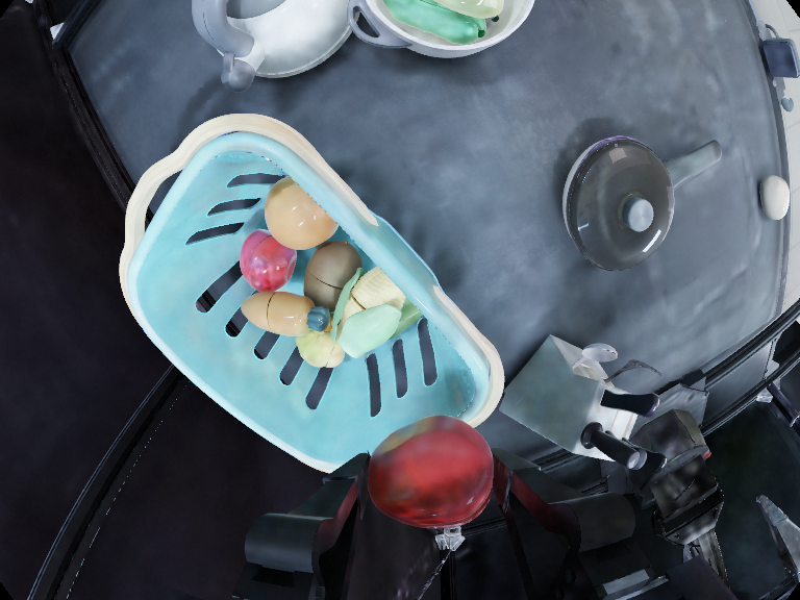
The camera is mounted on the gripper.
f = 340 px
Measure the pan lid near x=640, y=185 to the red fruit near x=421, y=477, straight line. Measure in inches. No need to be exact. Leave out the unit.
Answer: 10
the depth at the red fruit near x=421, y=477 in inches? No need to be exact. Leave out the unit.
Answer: 4
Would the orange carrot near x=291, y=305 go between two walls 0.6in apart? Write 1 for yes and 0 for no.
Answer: 0
